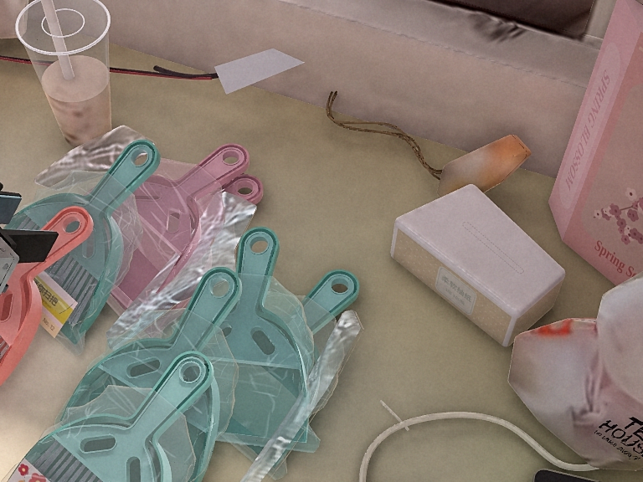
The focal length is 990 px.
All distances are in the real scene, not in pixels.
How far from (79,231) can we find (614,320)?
48.1 centimetres

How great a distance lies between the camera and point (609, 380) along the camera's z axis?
82.5 cm

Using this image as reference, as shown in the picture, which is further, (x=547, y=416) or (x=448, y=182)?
(x=448, y=182)

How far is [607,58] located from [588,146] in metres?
0.091

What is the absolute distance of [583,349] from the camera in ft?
2.737

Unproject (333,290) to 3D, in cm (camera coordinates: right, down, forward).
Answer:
(1.1, 4.7, 93.5)

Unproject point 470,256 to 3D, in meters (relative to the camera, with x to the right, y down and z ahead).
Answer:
(0.139, 0.014, 0.919)

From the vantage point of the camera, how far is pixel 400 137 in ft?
3.482

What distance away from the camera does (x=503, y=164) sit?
98.7cm

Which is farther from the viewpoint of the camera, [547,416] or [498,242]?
[498,242]

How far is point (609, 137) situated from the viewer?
88.0cm

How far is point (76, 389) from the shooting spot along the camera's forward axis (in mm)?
860

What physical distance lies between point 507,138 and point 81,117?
0.436 metres

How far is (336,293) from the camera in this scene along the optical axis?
934 mm

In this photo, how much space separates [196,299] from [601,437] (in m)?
0.367

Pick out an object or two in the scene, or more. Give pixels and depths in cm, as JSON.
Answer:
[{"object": "small white box", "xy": [497, 279], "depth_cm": 90.4}]

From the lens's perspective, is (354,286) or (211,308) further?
(354,286)

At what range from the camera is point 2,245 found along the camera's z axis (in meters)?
0.772
